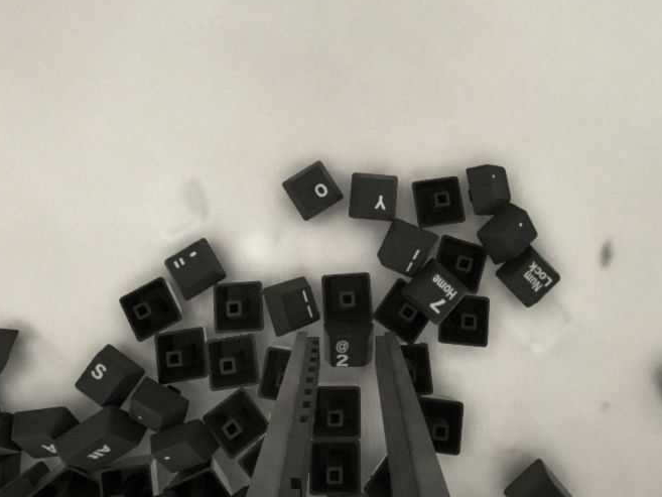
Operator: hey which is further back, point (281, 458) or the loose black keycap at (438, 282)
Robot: The loose black keycap at (438, 282) is deeper.
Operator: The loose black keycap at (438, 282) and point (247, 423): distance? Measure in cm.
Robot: 8.9 centimeters or so.
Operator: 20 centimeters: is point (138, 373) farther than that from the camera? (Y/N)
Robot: N
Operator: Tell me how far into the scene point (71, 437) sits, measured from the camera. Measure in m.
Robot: Estimated at 0.108 meters.
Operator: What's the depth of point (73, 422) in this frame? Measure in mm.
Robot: Roughly 114 millimeters from the viewpoint.
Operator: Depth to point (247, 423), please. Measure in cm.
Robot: Roughly 11.6 centimeters from the viewpoint.
